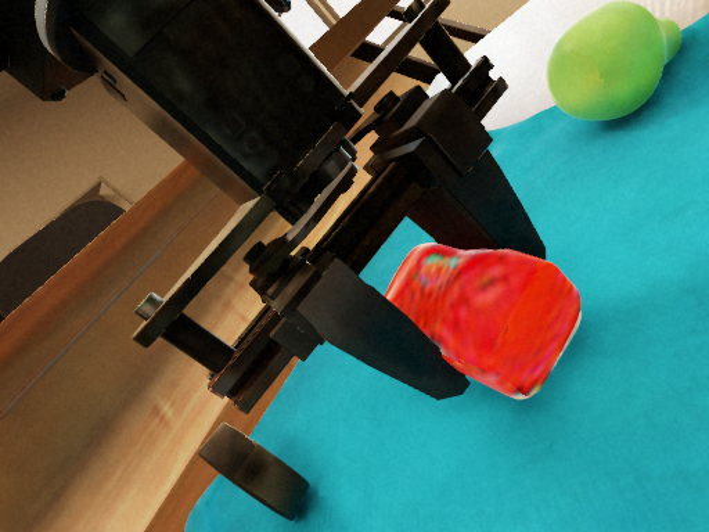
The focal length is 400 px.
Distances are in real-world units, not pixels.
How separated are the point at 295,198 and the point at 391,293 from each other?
5.0cm

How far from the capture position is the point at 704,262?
0.097 meters

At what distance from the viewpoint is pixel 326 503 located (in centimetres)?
13.8

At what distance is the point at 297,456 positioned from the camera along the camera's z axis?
6.71 inches

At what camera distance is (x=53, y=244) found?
3.707ft

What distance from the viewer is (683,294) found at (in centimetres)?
9.7

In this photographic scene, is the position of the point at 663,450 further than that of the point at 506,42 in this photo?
No

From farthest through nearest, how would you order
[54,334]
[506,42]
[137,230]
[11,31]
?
[506,42] > [137,230] > [54,334] > [11,31]

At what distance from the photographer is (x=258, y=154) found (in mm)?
77

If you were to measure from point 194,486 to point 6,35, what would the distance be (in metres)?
0.229

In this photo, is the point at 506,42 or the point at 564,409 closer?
the point at 564,409

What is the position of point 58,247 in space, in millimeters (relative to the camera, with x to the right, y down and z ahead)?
(-835, -53, 1138)

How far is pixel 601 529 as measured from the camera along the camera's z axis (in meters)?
0.078

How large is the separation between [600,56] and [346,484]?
175mm

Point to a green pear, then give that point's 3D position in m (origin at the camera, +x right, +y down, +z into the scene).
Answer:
(601, 46), at (0.088, -0.078, 0.143)

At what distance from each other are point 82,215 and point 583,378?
142.0 centimetres

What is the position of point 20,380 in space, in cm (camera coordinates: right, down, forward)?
(-15.3, 5.2, 18.4)

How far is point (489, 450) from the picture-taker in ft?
0.347
